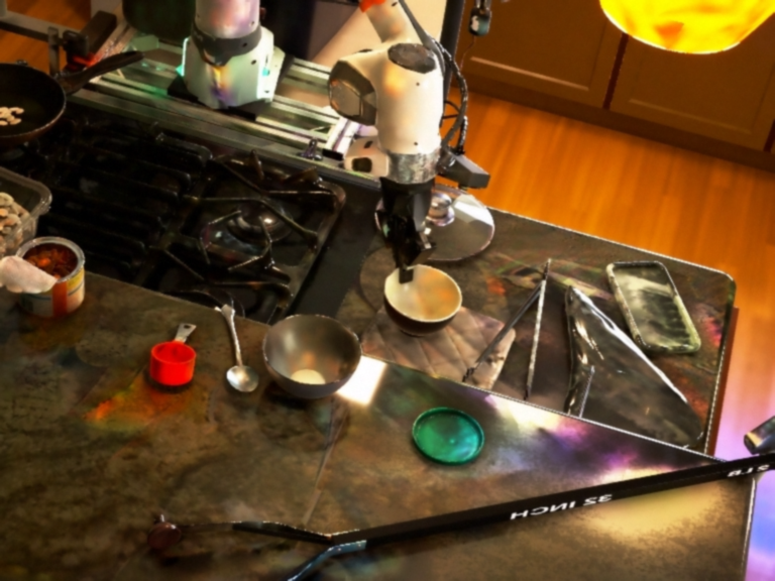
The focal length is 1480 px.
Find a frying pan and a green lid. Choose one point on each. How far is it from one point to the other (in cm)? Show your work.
Frying pan: pixel (37, 88), depth ≈ 240.1 cm
Green lid: pixel (441, 430), depth ≈ 182.9 cm
Offset in the image plane ≈ 80.7 cm
Depth offset = 240.1 − 182.9 = 57.2 cm
Straight-line distance = √(offset in the image plane² + depth offset²) = √(80.7² + 57.2²) = 98.9 cm
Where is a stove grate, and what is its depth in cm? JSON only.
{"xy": [190, 183], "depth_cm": 232.2}
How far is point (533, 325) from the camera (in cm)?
223.7
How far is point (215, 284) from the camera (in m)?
2.133
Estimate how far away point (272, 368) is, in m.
1.786
